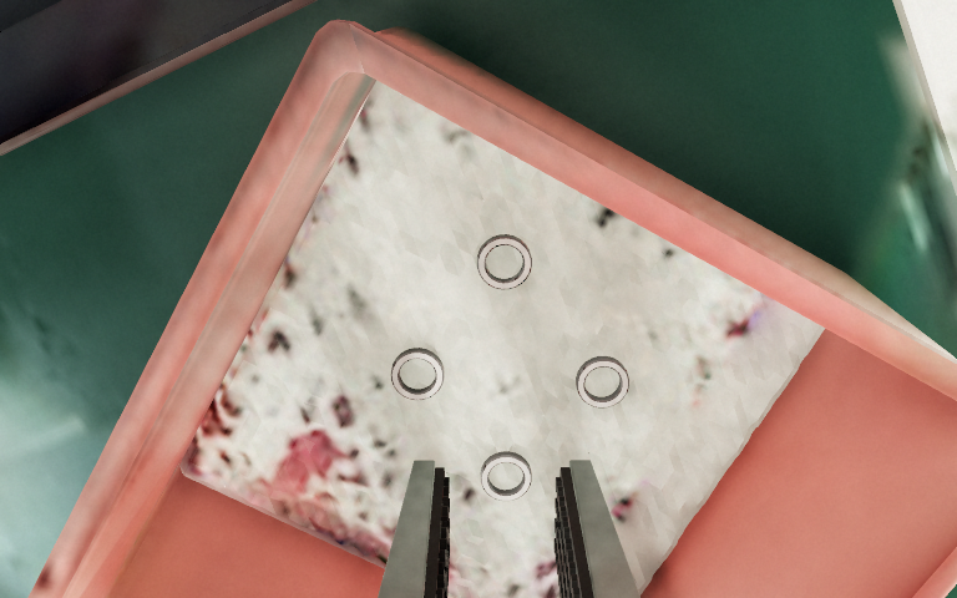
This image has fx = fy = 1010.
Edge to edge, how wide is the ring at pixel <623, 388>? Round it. 1 centimetre
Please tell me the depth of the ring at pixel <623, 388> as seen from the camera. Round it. 21 centimetres
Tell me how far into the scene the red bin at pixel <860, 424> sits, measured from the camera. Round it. 19 centimetres
